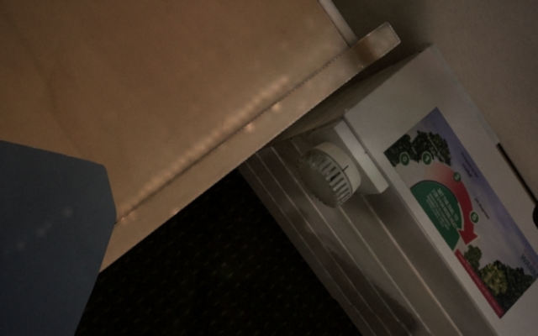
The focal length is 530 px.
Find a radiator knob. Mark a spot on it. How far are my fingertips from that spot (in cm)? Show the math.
Where the fingertips would meet: pixel (326, 189), depth ≈ 8.9 cm
Radiator knob: pixel (329, 174), depth ≈ 48.1 cm
Ahead = object depth - fingertip depth = 48.1 - 8.9 = 39.2 cm
Right of the fingertips ≈ 4.6 cm
Down from the fingertips ≈ 0.2 cm
Straight-line distance = sqrt(ahead^2 + right^2 + down^2) = sqrt(39.2^2 + 4.6^2 + 0.2^2) = 39.5 cm
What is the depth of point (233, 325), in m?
1.04
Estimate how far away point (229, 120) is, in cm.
35.7
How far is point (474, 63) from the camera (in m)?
0.49
